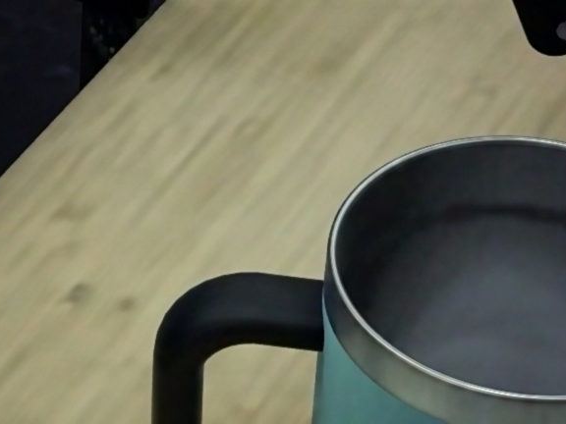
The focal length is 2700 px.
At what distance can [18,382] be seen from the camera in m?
0.722

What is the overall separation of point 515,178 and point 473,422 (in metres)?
0.086

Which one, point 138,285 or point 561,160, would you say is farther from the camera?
point 138,285

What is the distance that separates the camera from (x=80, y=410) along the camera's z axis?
0.715 metres

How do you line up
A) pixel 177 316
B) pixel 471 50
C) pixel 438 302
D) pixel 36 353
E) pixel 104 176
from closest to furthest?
pixel 177 316 → pixel 438 302 → pixel 36 353 → pixel 104 176 → pixel 471 50

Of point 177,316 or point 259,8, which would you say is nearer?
point 177,316

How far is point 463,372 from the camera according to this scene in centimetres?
67.5

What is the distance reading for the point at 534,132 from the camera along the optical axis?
2.680ft

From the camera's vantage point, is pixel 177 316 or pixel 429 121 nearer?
pixel 177 316

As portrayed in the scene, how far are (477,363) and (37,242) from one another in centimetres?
15.3

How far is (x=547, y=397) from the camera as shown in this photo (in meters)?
0.564

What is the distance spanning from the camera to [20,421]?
2.332 feet

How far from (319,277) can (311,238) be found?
0.017 metres

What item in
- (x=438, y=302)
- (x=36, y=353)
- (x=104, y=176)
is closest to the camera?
(x=438, y=302)

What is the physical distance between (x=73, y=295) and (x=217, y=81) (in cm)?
10.7

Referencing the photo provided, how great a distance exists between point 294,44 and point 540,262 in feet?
0.697

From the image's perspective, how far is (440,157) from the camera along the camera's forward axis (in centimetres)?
62.8

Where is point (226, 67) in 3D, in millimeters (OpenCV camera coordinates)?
(-17, -45, 833)

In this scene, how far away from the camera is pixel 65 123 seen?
808 mm

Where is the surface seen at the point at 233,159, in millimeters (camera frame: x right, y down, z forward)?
(-15, -16, 799)

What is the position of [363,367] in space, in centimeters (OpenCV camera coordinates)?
(1.7, 3.4, 58.3)

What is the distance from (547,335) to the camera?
26.13 inches
